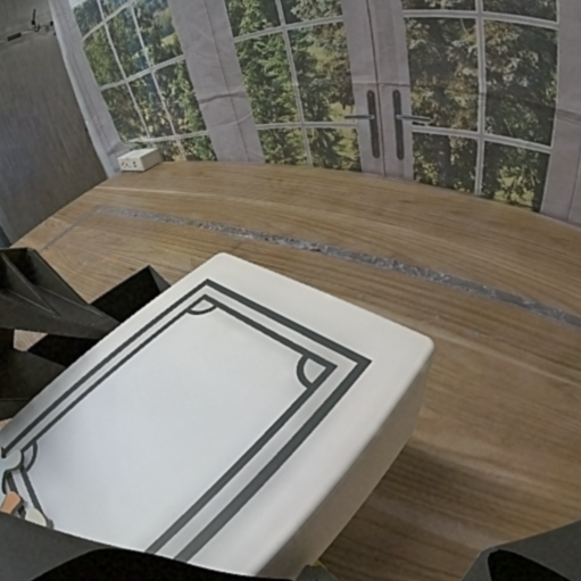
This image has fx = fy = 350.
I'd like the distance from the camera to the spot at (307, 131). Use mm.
651 mm
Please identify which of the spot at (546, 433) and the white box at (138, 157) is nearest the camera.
The spot at (546, 433)
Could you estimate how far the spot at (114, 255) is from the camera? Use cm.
54.9 cm
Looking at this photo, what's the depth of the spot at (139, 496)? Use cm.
8.2 cm
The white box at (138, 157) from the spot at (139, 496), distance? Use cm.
98.3 cm
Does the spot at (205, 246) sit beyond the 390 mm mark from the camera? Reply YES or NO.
YES
